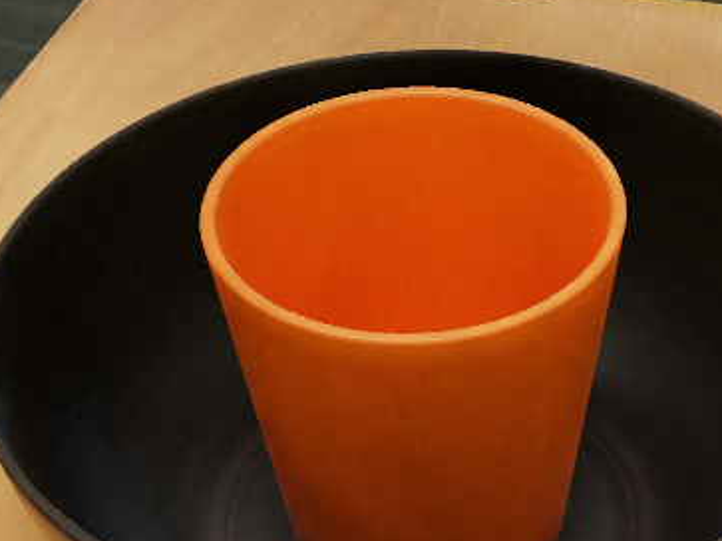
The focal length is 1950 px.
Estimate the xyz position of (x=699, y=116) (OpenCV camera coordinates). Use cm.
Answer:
(7.2, -3.3, 41.6)

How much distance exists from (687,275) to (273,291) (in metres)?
0.097

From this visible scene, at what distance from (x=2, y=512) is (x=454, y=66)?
0.139 metres

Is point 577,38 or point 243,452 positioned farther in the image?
point 577,38

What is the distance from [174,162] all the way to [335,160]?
2.08 inches

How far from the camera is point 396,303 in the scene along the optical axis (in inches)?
16.19

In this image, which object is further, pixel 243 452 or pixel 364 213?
pixel 243 452

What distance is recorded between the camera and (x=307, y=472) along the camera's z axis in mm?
366

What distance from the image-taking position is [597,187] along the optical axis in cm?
36.6

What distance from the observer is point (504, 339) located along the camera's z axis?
1.087 ft

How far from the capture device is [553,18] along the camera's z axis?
0.575 metres

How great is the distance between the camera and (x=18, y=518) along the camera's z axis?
16.76 inches

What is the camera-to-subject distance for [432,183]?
39.7 centimetres

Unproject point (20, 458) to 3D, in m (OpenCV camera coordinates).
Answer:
(-0.064, 0.035, 0.371)

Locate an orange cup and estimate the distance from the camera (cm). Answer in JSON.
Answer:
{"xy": [422, 347], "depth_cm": 32.9}

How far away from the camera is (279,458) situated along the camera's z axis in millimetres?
374

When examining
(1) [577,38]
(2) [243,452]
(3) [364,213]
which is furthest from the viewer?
(1) [577,38]

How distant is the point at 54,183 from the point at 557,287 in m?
0.105
